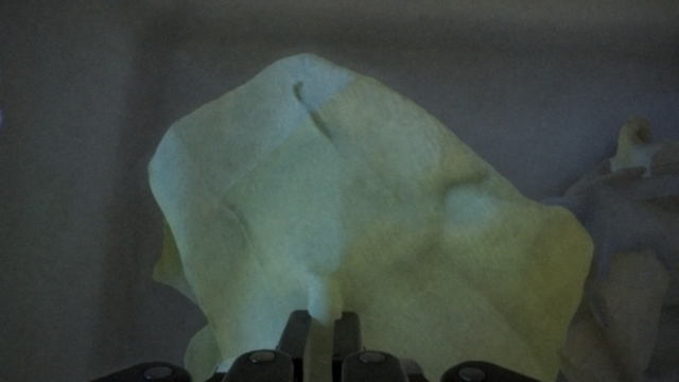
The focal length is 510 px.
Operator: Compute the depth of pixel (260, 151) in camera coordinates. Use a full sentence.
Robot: The camera sees pixel (260, 151) at a depth of 0.183 m.
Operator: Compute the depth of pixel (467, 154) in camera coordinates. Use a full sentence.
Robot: The camera sees pixel (467, 154) at a depth of 0.175 m.
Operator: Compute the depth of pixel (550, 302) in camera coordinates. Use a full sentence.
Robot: The camera sees pixel (550, 302) at a depth of 0.184 m.
